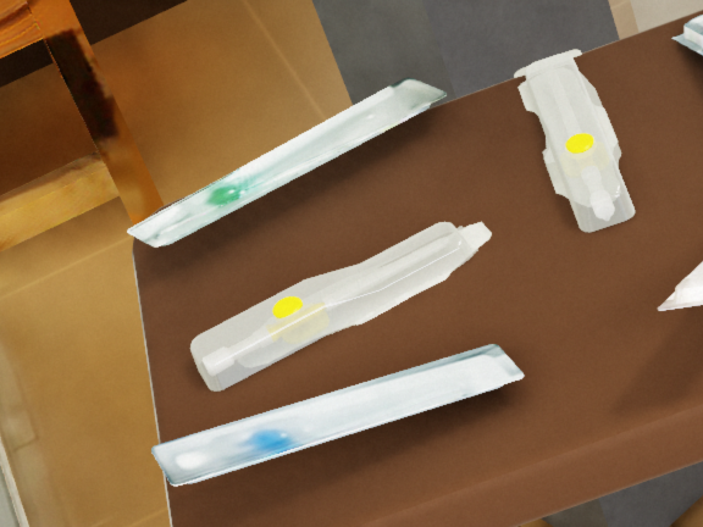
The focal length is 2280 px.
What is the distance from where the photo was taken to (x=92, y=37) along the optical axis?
257.8cm

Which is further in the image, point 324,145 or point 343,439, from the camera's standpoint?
point 324,145

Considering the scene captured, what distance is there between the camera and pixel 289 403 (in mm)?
870

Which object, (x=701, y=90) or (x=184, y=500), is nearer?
(x=184, y=500)

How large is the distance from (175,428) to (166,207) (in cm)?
14.6

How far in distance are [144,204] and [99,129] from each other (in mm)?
100

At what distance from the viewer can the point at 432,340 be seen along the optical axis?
872 millimetres

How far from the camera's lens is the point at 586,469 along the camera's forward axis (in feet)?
2.65

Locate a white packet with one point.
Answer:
(570,125)

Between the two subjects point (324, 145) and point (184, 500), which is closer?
point (184, 500)

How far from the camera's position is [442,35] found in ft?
4.68

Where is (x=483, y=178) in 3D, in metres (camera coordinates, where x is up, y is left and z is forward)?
(0.035, -0.055, 0.940)

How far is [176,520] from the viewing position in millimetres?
841

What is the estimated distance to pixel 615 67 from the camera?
97.1 cm

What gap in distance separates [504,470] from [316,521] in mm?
70

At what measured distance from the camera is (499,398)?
83.5 centimetres

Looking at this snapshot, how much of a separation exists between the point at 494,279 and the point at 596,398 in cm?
8.7

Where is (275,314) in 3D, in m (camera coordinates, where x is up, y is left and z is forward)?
(-0.020, 0.030, 0.893)
